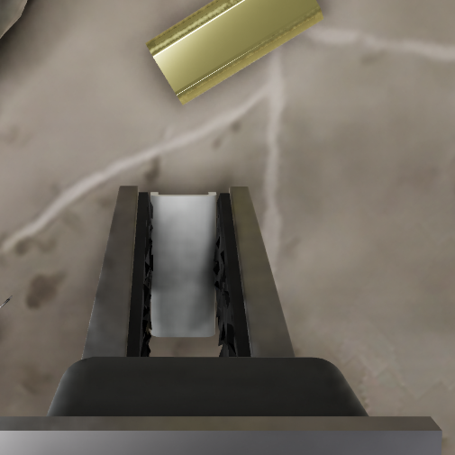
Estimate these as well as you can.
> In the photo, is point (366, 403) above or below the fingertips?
Below.
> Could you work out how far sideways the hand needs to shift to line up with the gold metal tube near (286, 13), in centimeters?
Right: 2.3 cm.
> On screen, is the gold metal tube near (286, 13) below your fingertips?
No.
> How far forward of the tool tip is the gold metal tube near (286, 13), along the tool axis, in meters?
Roughly 0.027 m.
